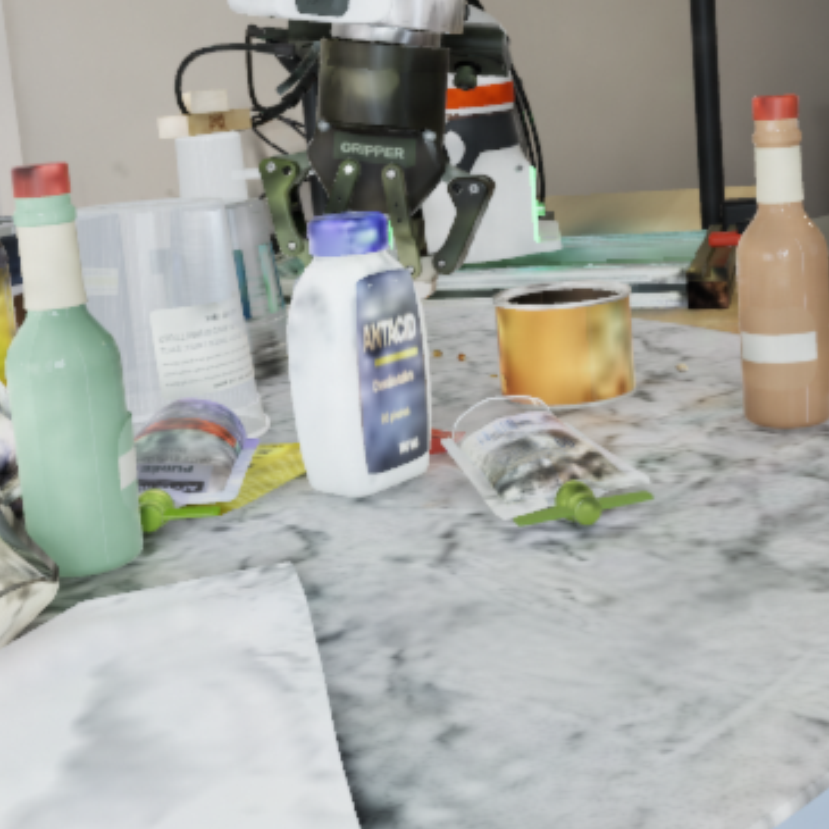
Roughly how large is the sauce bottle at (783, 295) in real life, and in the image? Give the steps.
Real span ≈ 16.4 cm
Opposite edges: (776, 120), (790, 428)
Span in pixels = √((790 - 776)² + (428 - 120)²) = 308 px
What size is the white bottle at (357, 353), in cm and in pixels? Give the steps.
Real span ≈ 11.8 cm
Opposite edges: (348, 256), (372, 495)
Span in pixels = √((372 - 348)² + (495 - 256)²) = 240 px
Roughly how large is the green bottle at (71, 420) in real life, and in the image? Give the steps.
Real span ≈ 16.2 cm
Opposite edges: (42, 197), (92, 574)
Span in pixels = √((92 - 42)² + (574 - 197)²) = 380 px
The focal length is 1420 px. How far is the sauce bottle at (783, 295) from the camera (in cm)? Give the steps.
Depth = focal length × real span / span in pixels = 1420 × 16.4 / 308 = 75.6 cm
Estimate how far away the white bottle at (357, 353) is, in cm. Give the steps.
Depth = focal length × real span / span in pixels = 1420 × 11.8 / 240 = 69.8 cm
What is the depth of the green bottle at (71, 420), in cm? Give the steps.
Depth = focal length × real span / span in pixels = 1420 × 16.2 / 380 = 60.5 cm
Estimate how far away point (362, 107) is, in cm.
79.1
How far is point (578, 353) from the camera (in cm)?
83.8
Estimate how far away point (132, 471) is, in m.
0.62
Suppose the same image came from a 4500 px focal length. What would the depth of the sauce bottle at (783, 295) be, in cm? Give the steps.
Depth = focal length × real span / span in pixels = 4500 × 16.4 / 308 = 239.6 cm
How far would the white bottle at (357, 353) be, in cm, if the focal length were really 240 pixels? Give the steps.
Depth = focal length × real span / span in pixels = 240 × 11.8 / 240 = 11.8 cm
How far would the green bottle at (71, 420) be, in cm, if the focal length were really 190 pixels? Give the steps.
Depth = focal length × real span / span in pixels = 190 × 16.2 / 380 = 8.1 cm
